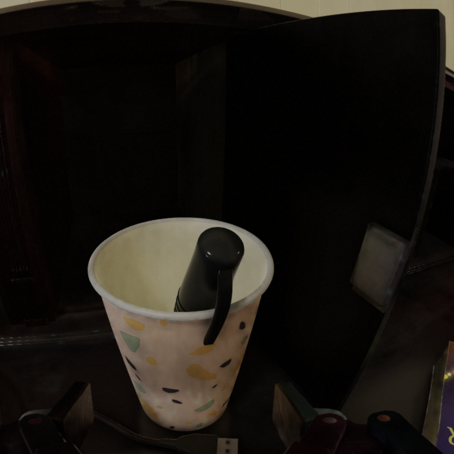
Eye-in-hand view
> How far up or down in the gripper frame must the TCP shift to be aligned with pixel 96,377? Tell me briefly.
Move 2.1 centimeters down.
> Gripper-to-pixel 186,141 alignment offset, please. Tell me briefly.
The move is 0.3 centimeters right and 21.7 centimeters up.
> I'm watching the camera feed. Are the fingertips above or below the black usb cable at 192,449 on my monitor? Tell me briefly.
In the image, the fingertips are above the black usb cable at 192,449.
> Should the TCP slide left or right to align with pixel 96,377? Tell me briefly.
From what I can see, left.
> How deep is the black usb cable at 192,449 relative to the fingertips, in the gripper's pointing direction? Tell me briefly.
Approximately 1.0 centimeters.
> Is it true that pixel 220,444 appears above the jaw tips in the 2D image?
No.
